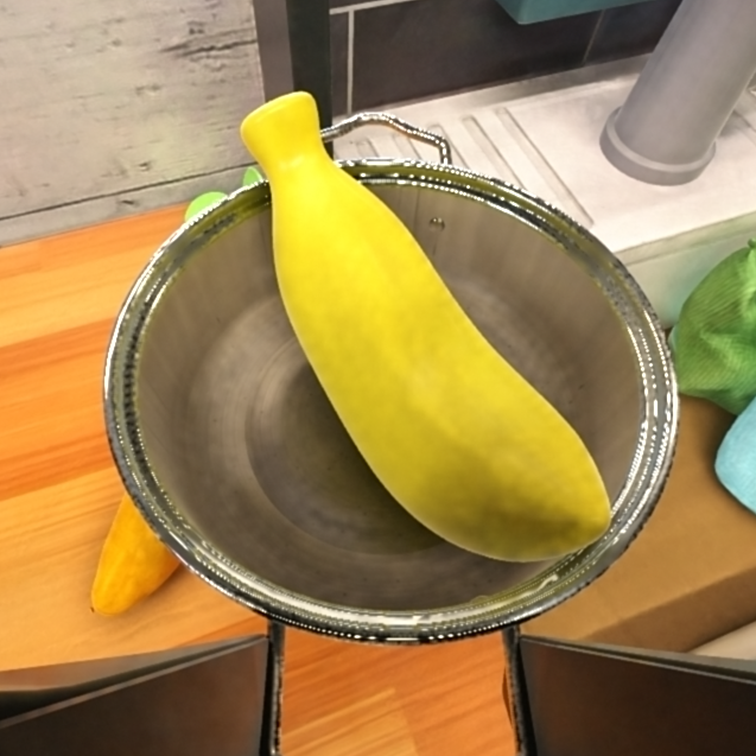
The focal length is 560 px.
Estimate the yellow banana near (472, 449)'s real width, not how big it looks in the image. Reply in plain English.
Around 3.0 cm across.
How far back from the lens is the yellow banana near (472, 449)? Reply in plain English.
8.1 cm from the camera.
